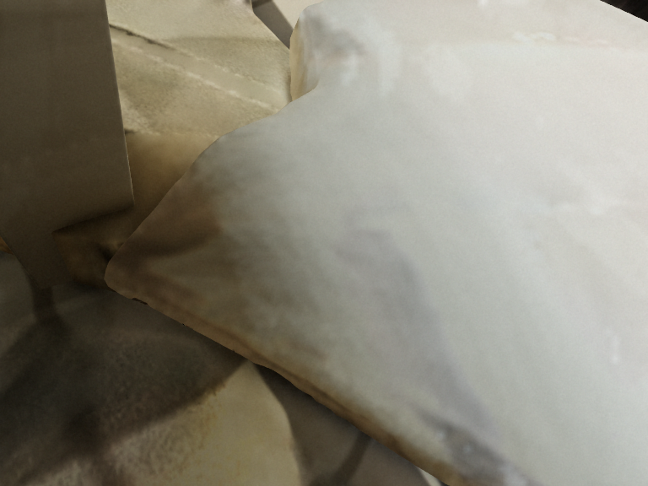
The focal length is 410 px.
Let me know the depth of the spot at <632, 183>. Round it. Say it as you would aloud.
Answer:
seven inches
Between the spot at <333, 134> and the spot at <69, 386>, what's the distance? Round it. Say it as you would aloud.
Answer:
six inches
For this image, determine the depth of the spot at <69, 386>. Round it. Say it as you would aloud.
Answer:
seven inches
Checking: how far is the spot at <413, 446> from my camera right now? Round it. Say it as you would aloud.
Answer:
seven inches
Does the spot at <58, 89> or the spot at <578, 456> sit farther from the camera?
Answer:
the spot at <578, 456>
